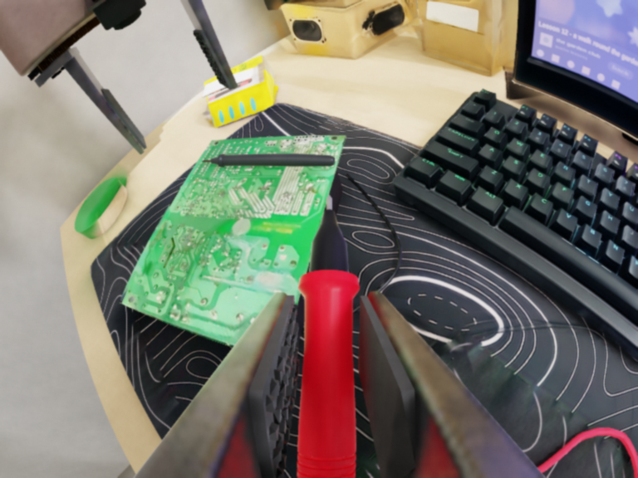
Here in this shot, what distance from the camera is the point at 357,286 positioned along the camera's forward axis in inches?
3.58

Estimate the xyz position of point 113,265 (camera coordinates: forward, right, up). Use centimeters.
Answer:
(25.8, -21.1, -2.8)

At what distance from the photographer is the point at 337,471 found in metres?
0.06

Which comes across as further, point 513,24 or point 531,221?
point 513,24

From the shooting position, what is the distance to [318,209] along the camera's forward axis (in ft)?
0.53

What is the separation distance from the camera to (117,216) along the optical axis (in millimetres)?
311

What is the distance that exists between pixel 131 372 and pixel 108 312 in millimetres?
73

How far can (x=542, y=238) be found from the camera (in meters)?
0.14

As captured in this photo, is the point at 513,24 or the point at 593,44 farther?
the point at 513,24

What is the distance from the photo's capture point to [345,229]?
0.677 ft

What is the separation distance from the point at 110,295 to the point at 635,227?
0.42 meters

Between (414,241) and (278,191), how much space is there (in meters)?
0.09

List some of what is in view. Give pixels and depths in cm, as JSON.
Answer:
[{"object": "red probe", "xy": [337, 413], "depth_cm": 7.0}, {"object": "keyboard", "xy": [535, 193], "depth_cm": 15.3}, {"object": "green disc", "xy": [95, 225], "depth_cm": 29.1}, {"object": "black cord", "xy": [386, 283], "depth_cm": 17.1}, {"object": "yellow carton", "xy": [253, 99], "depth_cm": 31.5}]

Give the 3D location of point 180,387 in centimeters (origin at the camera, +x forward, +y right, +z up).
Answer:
(17.2, -9.4, -10.0)

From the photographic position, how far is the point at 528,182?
15.8 centimetres

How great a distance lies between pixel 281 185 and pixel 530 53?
22.7 centimetres

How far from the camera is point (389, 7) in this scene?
363 mm
